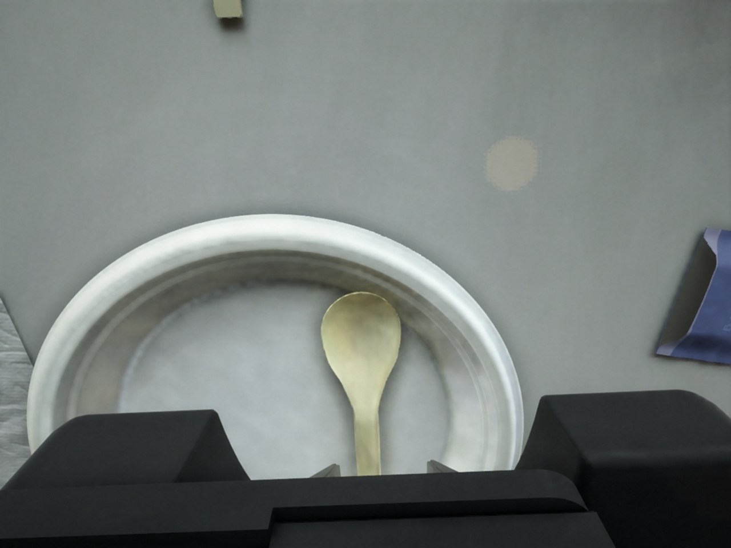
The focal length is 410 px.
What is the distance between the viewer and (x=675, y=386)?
0.694ft

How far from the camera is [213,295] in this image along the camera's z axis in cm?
18.4

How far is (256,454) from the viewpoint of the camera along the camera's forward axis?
210 mm

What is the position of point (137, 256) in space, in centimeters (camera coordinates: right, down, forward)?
(-8.7, -0.7, 15.8)

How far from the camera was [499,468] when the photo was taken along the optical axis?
0.20 m

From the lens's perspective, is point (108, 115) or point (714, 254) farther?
point (714, 254)

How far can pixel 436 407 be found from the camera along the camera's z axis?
0.679 ft

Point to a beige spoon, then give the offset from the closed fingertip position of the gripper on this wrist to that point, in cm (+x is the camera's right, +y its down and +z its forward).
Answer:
[357, 362], offset (-1.0, -3.2, 4.0)

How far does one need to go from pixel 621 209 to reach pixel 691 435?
0.17m

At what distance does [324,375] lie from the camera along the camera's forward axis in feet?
0.65

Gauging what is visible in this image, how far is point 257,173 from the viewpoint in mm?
170

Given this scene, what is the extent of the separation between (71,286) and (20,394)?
0.204ft

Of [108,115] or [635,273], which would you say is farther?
[635,273]

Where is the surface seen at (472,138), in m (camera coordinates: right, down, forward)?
(0.044, -0.056, 0.170)

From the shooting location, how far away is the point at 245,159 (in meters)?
0.17

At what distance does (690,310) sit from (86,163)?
27.6 cm

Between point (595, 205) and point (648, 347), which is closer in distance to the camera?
point (595, 205)

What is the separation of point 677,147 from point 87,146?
0.797 feet
